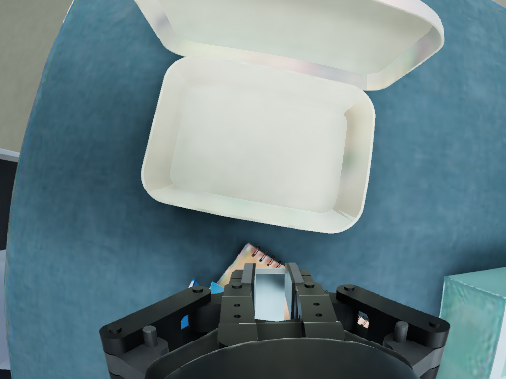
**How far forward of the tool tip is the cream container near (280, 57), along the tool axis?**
Something like 3.1 in.

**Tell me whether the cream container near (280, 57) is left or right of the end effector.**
Pretty sure it's right.

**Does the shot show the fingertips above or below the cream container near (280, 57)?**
In the shot, the fingertips are below the cream container near (280, 57).

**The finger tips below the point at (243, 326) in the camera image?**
No.

